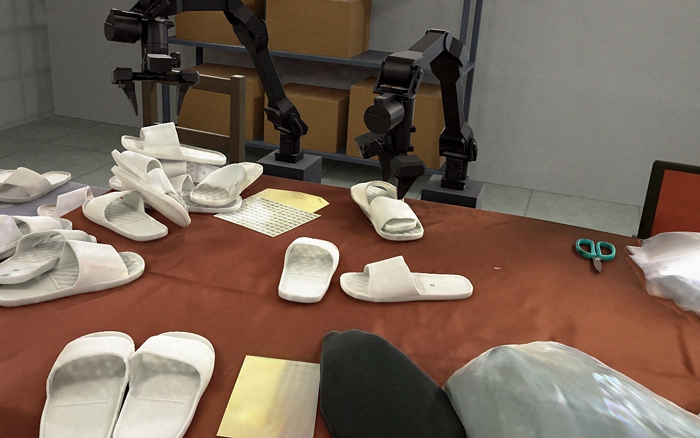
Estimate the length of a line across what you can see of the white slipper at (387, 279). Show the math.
Physical size ~ 22.8 cm
Edge pixels: (340, 281), (462, 276)
Apparent size = sqrt((462 - 340)**2 + (281 - 276)**2) = 122 px
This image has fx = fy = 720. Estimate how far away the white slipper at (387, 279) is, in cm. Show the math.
Distance = focal length * physical size / apparent size = 720 * 22.8 / 122 = 134.6 cm
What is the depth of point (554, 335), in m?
1.169
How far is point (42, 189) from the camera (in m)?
1.886
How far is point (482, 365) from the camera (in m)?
0.887
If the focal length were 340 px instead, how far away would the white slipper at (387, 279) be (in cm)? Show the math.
Distance = focal length * physical size / apparent size = 340 * 22.8 / 122 = 63.5 cm
